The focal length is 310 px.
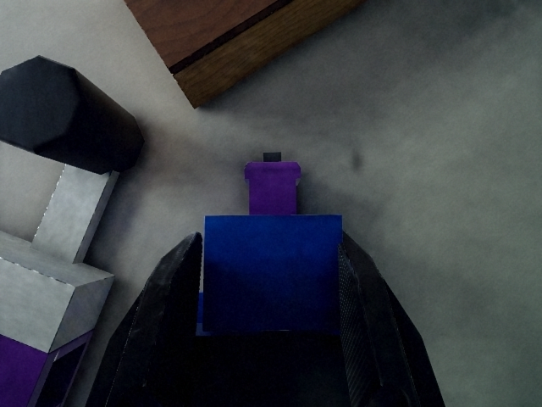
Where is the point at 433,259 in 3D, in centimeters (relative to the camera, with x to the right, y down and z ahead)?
(7.2, 2.5, 13.8)

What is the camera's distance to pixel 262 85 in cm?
14.5

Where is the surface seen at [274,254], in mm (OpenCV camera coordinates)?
(1, 16, 98)

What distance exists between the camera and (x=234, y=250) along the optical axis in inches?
3.86

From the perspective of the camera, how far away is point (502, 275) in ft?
0.451

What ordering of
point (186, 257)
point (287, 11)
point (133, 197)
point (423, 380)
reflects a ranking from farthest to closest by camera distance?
1. point (133, 197)
2. point (287, 11)
3. point (186, 257)
4. point (423, 380)

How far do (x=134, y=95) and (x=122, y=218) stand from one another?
0.057 meters

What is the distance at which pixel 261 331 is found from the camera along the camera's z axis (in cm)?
10.1

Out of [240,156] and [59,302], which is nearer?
[59,302]

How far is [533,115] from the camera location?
0.143m

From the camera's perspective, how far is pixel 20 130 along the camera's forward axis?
3.77 inches

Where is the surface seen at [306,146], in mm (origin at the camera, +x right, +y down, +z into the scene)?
(16, -26, 143)

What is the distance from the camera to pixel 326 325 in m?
0.096

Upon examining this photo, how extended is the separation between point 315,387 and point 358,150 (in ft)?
0.318

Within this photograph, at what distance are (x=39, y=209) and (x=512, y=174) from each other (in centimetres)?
21.4

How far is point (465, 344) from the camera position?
13.5 cm

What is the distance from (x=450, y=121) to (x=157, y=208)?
140 millimetres

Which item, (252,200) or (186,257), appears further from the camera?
(252,200)

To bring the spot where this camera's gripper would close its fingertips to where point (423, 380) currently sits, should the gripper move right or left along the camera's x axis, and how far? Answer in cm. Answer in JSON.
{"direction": "right", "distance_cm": 3.3}

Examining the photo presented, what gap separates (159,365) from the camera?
0.224 feet

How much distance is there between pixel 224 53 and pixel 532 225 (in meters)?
0.151

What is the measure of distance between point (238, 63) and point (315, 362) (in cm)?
11.6

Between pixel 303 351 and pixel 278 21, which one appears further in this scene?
pixel 278 21

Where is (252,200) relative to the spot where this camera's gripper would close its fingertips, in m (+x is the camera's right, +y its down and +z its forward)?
(-0.008, -0.011, 0.010)

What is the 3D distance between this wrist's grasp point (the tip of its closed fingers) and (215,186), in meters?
0.045

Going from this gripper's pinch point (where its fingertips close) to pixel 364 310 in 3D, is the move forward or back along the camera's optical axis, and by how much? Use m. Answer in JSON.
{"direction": "back", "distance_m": 0.035}

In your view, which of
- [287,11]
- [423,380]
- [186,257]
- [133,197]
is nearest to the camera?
[423,380]
